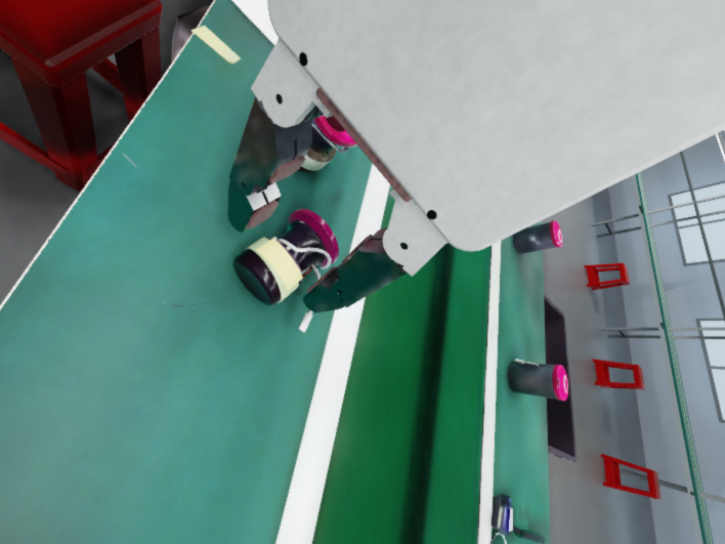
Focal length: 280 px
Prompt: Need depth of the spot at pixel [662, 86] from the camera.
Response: 83 millimetres

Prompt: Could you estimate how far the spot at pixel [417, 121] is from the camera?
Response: 122 millimetres

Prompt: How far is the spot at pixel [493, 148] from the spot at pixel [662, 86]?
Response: 45 millimetres

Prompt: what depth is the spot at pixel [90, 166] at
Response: 714 millimetres

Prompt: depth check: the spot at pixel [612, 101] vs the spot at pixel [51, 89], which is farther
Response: The spot at pixel [51, 89]

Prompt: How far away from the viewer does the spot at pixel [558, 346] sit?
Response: 1457 millimetres

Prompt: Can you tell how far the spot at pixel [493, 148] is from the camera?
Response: 113 millimetres

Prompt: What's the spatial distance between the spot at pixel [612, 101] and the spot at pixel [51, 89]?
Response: 793 millimetres

